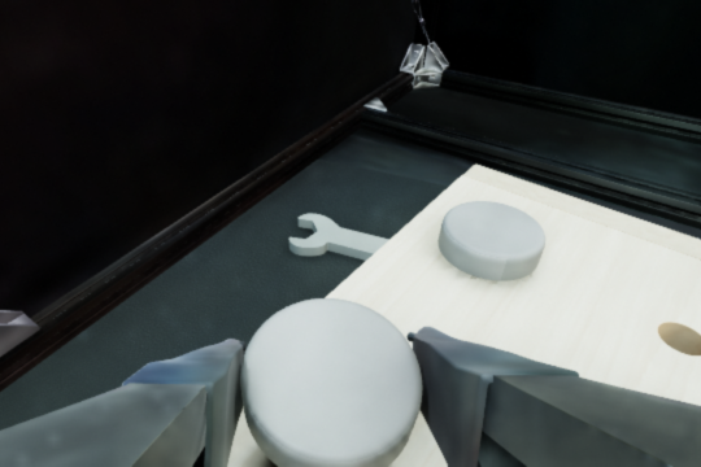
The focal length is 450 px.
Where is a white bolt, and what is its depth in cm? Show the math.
Pixel: (340, 354)
Edges: (240, 382), (421, 382)
Apparent size = 421 - 240 = 181 px
Physical size ~ 3.3 cm
Distance = focal length * physical size / apparent size = 450 * 3.3 / 181 = 8.2 cm
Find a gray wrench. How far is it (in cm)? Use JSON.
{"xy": [347, 243], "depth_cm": 35.2}
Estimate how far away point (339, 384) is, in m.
0.081
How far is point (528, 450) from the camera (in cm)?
5.6
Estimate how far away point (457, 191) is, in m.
0.194
